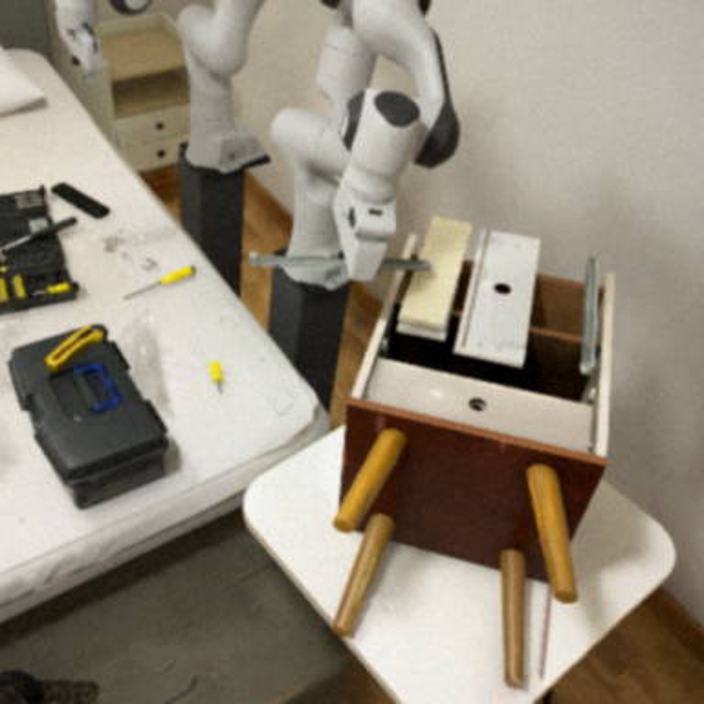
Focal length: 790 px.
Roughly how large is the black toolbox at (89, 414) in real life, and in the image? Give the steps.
Physical size ~ 36.6 cm
Opposite edges: (45, 339), (133, 489)
Apparent size = sqrt((133 - 45)**2 + (489 - 339)**2) = 174 px
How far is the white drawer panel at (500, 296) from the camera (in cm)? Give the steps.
Physical size ~ 11.0 cm
Opposite edges: (467, 289), (531, 303)
Apparent size = sqrt((531 - 467)**2 + (303 - 289)**2) = 66 px
Distance from the camera = focal length * physical size / apparent size = 790 * 11.0 / 66 = 131.7 cm
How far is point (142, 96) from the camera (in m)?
2.974
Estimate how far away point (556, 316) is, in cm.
146.5
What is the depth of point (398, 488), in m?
1.295
